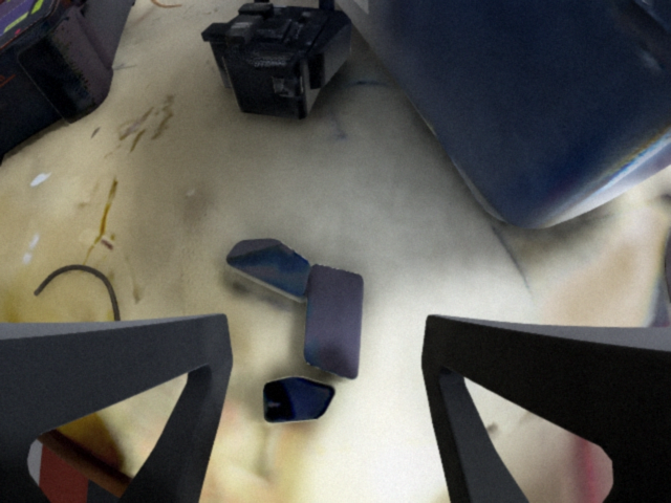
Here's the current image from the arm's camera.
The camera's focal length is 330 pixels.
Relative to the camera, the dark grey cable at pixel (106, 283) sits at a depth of 12 cm.
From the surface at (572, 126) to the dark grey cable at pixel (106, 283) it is 17 cm.
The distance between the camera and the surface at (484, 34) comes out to 8 cm.
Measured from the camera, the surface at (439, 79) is 11 cm away.
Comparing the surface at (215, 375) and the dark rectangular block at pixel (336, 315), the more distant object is the dark rectangular block at pixel (336, 315).
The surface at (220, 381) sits 7 cm from the camera.
